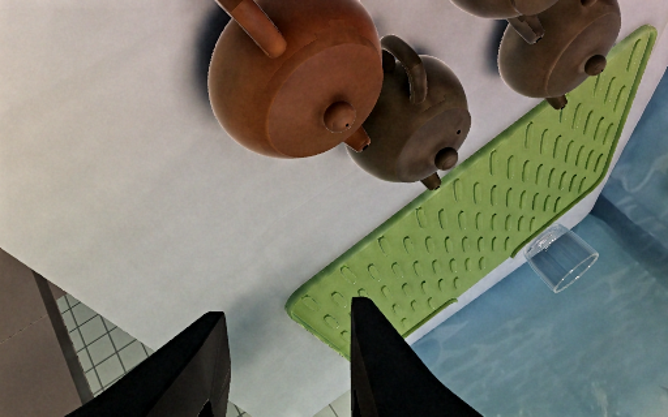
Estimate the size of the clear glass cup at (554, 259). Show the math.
True span ~ 7.2 cm
Edges: (538, 275), (578, 236)
Apparent span = sqrt((578 - 538)**2 + (275 - 236)**2) = 56 px
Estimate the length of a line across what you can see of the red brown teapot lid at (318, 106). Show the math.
True span ~ 5.7 cm
Edges: (276, 149), (374, 52)
Apparent span = sqrt((374 - 276)**2 + (149 - 52)**2) = 138 px
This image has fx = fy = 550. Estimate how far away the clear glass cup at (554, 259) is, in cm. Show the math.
Depth = focal length * true span / apparent span = 550 * 7.2 / 56 = 70.7 cm
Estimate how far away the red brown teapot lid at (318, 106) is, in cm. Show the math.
Depth = focal length * true span / apparent span = 550 * 5.7 / 138 = 22.7 cm
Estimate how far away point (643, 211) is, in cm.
73.0
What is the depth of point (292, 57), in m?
0.206
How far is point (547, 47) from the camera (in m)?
0.318
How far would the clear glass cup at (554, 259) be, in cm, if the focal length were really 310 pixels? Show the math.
Depth = focal length * true span / apparent span = 310 * 7.2 / 56 = 39.9 cm
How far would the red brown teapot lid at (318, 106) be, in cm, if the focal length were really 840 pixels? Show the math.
Depth = focal length * true span / apparent span = 840 * 5.7 / 138 = 34.7 cm
